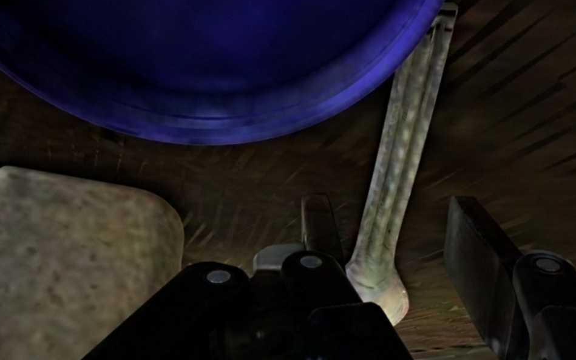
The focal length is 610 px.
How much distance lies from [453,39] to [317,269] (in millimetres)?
64

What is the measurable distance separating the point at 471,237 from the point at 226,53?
0.07 meters

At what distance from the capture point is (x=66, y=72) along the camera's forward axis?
0.14 m

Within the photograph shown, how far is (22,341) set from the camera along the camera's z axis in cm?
13.9

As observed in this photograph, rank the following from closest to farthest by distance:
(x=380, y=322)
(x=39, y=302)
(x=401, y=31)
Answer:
(x=380, y=322) → (x=401, y=31) → (x=39, y=302)

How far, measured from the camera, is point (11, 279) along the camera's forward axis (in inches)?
5.79

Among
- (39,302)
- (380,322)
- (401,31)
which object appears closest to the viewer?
(380,322)

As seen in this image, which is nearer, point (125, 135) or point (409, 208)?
point (125, 135)

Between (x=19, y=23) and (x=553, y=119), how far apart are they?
0.435ft

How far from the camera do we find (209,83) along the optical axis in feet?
0.49

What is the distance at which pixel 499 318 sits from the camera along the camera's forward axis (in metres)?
0.13

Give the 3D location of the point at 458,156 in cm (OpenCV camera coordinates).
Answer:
(4.8, -0.7, 17.3)

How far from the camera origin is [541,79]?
0.15m

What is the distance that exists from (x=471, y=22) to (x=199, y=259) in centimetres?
12.0

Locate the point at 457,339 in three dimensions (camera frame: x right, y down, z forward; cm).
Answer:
(7.1, 6.6, 25.7)

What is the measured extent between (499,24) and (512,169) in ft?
0.17

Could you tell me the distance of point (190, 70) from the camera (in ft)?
0.48

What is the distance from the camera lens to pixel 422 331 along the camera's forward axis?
25.1 centimetres

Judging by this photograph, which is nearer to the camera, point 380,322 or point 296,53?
point 380,322

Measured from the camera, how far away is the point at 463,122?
0.534 ft

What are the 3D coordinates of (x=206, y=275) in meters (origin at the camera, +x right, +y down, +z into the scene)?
(-0.015, 0.018, 0.116)

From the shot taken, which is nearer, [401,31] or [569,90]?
[401,31]

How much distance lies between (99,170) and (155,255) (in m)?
0.03
